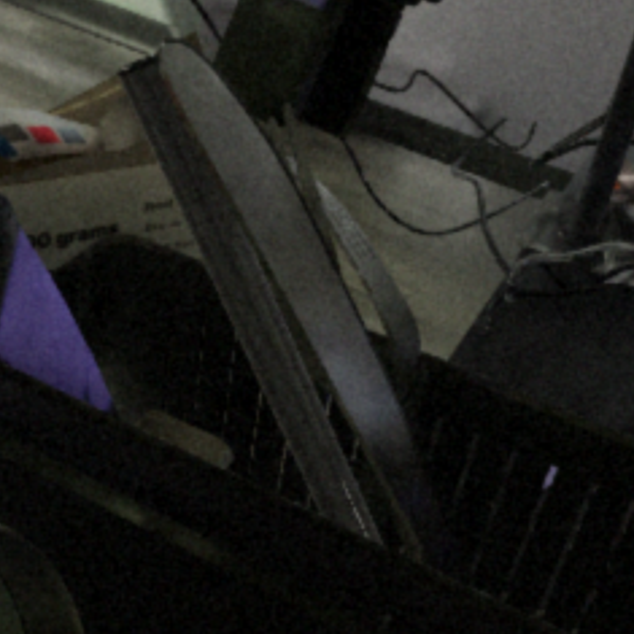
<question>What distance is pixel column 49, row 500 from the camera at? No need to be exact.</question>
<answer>It's 22 centimeters away.</answer>
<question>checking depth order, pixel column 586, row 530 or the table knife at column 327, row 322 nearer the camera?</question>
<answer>The table knife at column 327, row 322 sits closer.</answer>
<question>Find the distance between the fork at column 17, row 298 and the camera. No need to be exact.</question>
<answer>I'd estimate 22 centimeters.</answer>
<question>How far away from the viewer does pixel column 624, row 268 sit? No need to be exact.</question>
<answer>Pixel column 624, row 268 sits about 73 centimeters away.</answer>
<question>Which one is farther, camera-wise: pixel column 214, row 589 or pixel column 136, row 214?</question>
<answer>Pixel column 136, row 214.</answer>
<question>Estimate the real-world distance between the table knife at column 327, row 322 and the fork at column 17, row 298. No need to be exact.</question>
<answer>I'd say 10 centimeters.</answer>
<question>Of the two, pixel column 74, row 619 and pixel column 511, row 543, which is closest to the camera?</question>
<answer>It's pixel column 74, row 619.</answer>
